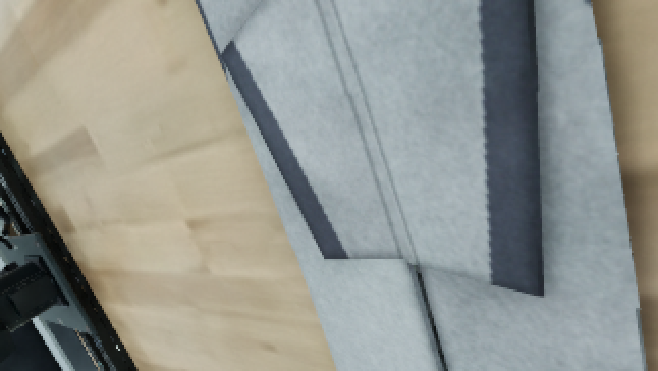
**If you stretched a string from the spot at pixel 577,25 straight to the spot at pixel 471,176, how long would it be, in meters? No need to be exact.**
0.06 m

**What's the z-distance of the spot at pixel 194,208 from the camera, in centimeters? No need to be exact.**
34 cm

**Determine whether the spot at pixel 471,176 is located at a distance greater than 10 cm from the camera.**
yes

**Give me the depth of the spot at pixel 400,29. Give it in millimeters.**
158 mm

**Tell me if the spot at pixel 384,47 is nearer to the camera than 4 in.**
no

